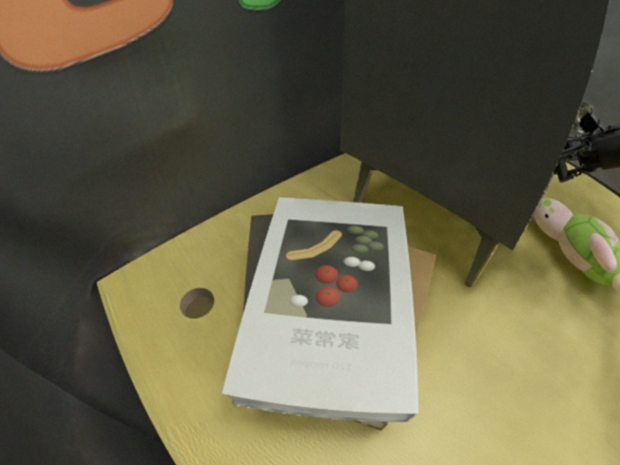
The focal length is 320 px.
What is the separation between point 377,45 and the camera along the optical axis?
0.357m

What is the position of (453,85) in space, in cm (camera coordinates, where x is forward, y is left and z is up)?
(31.1, -16.2, 16.9)

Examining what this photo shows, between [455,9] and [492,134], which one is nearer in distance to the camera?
[455,9]

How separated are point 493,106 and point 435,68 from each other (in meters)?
0.080

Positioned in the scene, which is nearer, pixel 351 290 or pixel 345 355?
pixel 345 355

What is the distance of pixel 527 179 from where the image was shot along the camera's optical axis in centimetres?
29.5

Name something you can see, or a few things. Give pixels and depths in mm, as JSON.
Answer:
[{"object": "white book", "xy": [345, 296], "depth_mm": 315}]

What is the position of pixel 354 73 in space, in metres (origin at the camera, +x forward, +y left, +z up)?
(0.412, -0.062, 0.226)

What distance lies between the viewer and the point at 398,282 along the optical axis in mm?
325

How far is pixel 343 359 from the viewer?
0.266 meters

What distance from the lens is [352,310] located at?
0.303m

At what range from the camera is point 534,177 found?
286 millimetres

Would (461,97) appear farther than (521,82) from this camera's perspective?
Yes

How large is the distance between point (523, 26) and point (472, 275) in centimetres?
35.3

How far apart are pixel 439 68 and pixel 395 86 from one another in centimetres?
7.2

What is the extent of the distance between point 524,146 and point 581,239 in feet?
0.966

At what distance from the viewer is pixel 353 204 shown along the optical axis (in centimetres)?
41.7

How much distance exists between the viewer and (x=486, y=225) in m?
0.370
